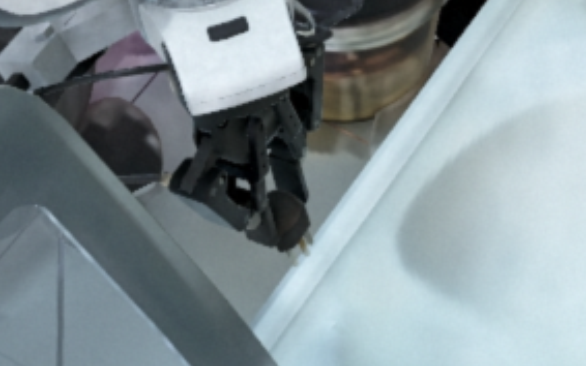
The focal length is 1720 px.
Query: Can you tell me whether the power plug at (x=299, y=222) or pixel (x=98, y=127) is closer to the camera?
Result: The power plug at (x=299, y=222)
Query: How far does the camera sit from pixel (x=396, y=340)?
Result: 1.42 m
Query: distance camera pixel (x=491, y=19)
Result: 1.45 m
Query: Guess how far pixel (x=116, y=29) is from the lens.
Result: 0.95 m
Query: How far does pixel (x=446, y=94) lie from the point of view of this shot?
Result: 1.41 m
Query: If you stretched a string from pixel (x=491, y=19) straight to the power plug at (x=299, y=222), how long would it be?
Result: 0.45 m
Query: Quick one: depth of pixel (x=518, y=313)?
Result: 1.56 m
Query: Guess how far pixel (x=79, y=149) is from the lens.
Result: 0.87 m
